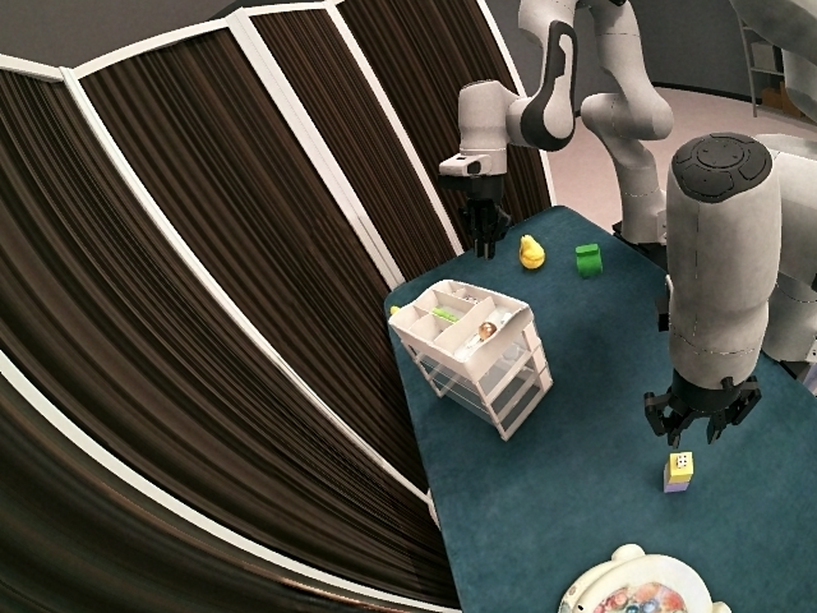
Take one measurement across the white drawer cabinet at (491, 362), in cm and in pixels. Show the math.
Actual span ≈ 31.7 cm
Edges: (436, 283), (528, 416)
Apparent span = √((528 − 436)² + (416 − 283)²) = 162 px
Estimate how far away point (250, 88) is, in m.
0.81
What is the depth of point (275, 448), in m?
0.53
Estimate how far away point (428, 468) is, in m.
0.67
